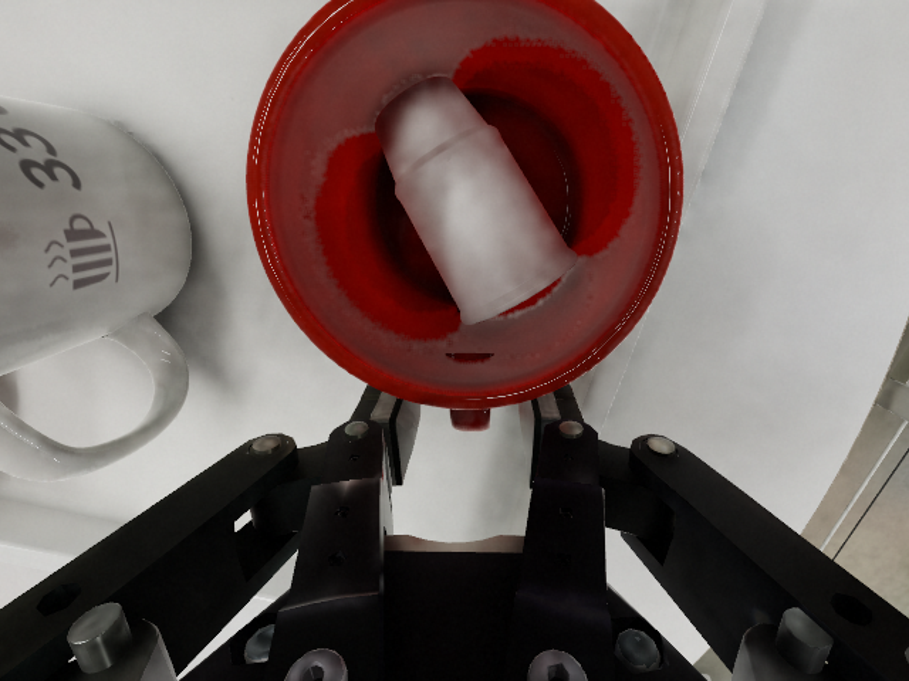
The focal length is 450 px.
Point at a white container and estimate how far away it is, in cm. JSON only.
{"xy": [441, 186], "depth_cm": 12.9}
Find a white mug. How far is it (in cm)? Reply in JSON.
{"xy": [51, 268], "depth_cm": 11.9}
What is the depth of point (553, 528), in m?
0.070
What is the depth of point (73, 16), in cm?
15.3
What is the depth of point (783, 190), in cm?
17.5
